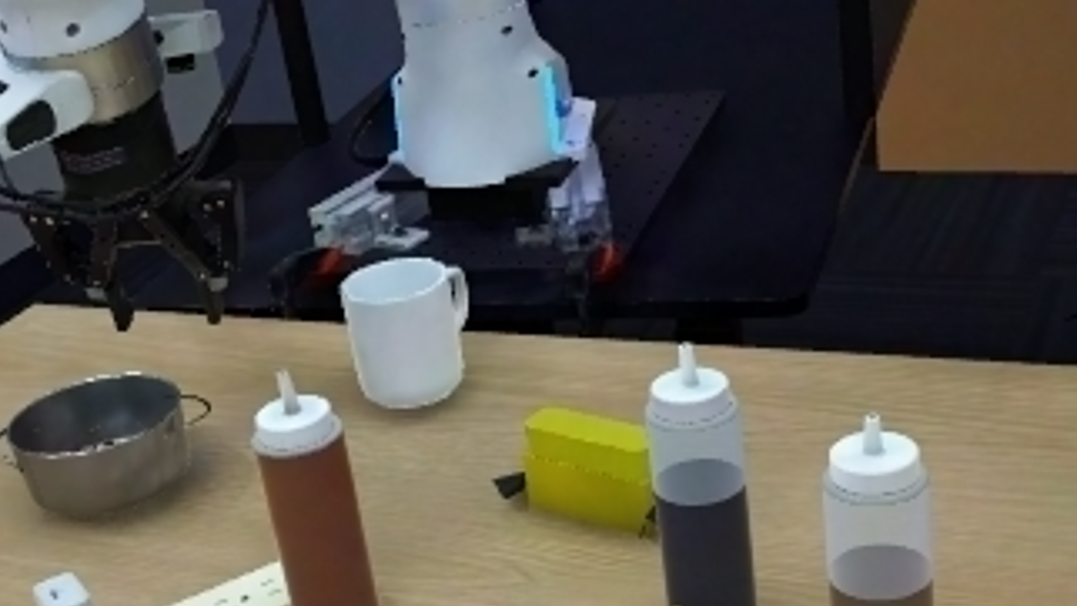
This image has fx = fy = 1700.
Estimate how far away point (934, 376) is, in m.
1.162
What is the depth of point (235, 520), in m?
1.118
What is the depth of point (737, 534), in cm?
87.7
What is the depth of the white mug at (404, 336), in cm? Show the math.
Physical span ≈ 11.5 cm
Opposite edges: (404, 257), (404, 408)
Span in pixels = 408 - 257 = 151 px
Distance from the camera = focal length * physical span / span in pixels = 1700 * 11.5 / 151 = 129.5 cm
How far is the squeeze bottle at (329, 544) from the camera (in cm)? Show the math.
Physical span ≈ 4.8 cm
Opposite edges: (277, 557), (364, 537)
Span in pixels = sqrt((364 - 277)^2 + (557 - 537)^2) = 89 px
Distance from the camera = focal length * physical span / span in pixels = 1700 * 4.8 / 89 = 91.7 cm
